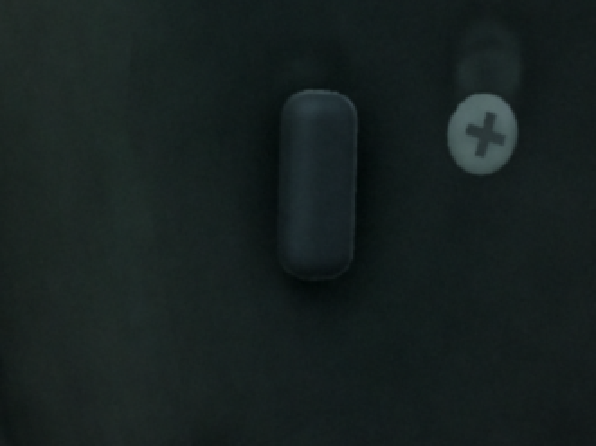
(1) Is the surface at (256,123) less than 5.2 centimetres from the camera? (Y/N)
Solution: N.
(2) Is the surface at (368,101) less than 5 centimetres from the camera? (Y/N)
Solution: N.
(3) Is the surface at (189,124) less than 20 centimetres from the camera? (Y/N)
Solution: Y.
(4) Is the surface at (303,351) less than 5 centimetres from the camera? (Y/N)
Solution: N.
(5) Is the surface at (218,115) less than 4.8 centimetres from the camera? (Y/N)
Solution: N.
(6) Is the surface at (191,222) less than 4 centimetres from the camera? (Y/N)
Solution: N.
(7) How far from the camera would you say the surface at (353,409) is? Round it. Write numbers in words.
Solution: Eleven centimetres.
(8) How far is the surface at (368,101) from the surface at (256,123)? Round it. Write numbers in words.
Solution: One centimetre.
